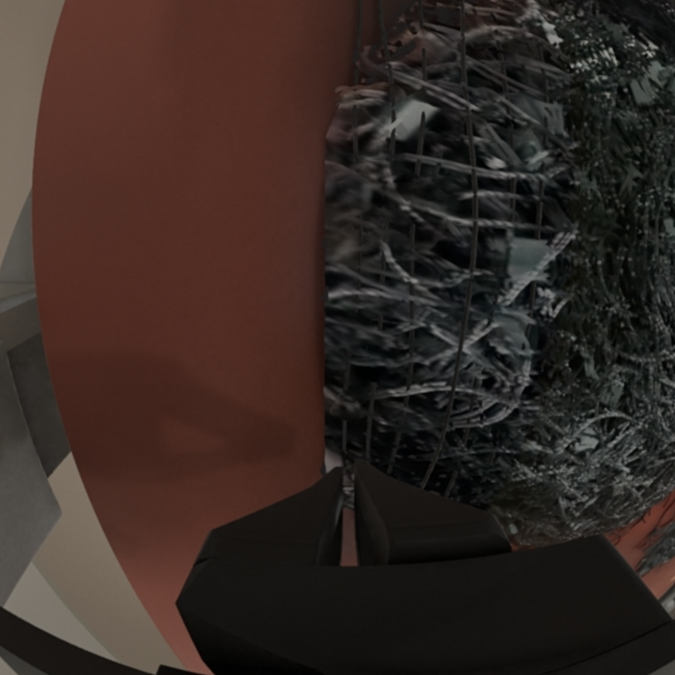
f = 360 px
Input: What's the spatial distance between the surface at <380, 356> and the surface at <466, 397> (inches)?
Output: Around 1.2 inches.
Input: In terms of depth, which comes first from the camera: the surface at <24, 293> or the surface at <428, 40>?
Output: The nearer one is the surface at <428, 40>.
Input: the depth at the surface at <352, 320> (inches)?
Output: It's 4.5 inches away.
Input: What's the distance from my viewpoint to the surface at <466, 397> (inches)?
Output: 4.4 inches from the camera.
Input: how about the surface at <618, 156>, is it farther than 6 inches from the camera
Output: No
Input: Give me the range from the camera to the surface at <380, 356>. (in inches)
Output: Around 4.5 inches.
